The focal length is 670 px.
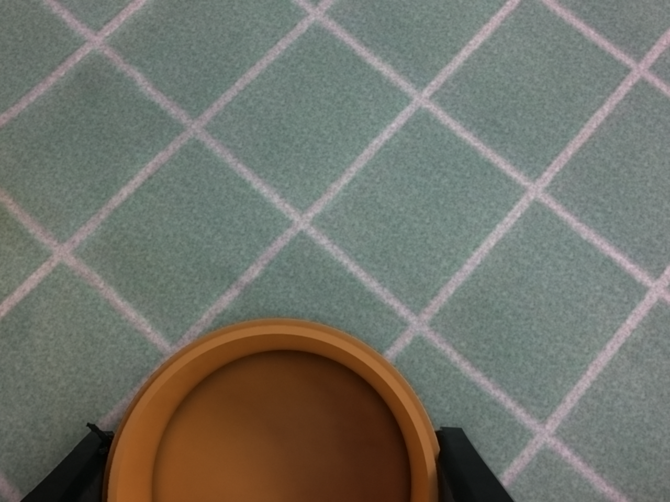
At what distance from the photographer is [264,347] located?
14.2 centimetres

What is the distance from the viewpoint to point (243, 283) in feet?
0.549

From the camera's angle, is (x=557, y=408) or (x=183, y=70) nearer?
(x=557, y=408)

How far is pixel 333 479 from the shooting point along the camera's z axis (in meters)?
0.141

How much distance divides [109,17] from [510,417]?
15.1 centimetres

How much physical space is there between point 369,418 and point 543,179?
0.259 feet

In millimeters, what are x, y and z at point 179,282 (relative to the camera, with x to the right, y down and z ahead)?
(-39, 8, 167)

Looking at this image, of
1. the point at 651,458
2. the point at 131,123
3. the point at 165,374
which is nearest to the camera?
the point at 165,374

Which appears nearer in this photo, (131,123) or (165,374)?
(165,374)

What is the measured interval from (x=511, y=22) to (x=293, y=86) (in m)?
0.064

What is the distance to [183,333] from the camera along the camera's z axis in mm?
164

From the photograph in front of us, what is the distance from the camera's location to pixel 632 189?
0.175m

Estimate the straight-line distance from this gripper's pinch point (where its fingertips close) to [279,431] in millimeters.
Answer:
11

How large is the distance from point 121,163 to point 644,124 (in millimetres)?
140

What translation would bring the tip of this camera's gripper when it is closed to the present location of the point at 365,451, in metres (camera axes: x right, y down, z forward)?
(0.018, 0.000, 0.009)

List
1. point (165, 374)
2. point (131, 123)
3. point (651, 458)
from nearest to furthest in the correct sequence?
1. point (165, 374)
2. point (651, 458)
3. point (131, 123)

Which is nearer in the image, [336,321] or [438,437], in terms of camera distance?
[438,437]

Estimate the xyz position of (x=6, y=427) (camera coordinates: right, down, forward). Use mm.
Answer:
(-78, 42, 158)

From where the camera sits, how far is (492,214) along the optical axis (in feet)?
0.567

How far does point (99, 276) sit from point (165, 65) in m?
0.061

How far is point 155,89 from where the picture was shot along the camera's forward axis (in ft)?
0.594

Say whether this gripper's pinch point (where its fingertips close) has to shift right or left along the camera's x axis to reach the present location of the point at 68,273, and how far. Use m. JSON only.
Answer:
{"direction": "left", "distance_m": 0.056}

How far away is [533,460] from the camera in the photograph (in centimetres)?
15.7

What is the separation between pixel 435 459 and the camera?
12.1 cm

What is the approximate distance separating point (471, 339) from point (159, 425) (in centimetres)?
7.6

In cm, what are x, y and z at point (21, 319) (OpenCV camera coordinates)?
(-7.7, 1.7, 16.5)
